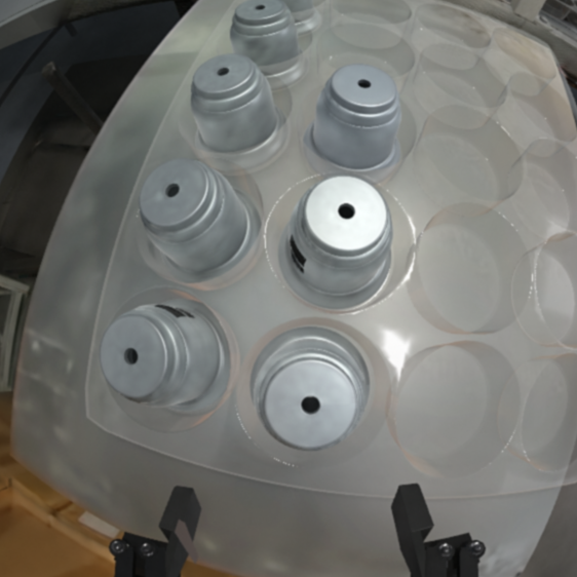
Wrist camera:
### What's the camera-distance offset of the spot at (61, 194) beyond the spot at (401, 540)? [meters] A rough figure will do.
0.96 m, approximately.

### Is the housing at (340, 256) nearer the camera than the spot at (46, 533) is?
yes

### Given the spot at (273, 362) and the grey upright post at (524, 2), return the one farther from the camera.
I think the grey upright post at (524, 2).

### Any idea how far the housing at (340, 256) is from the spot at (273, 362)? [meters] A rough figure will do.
It comes to 0.07 m.

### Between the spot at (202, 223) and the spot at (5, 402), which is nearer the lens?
Should be the spot at (202, 223).

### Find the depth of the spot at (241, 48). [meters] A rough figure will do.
Close to 0.25 m.

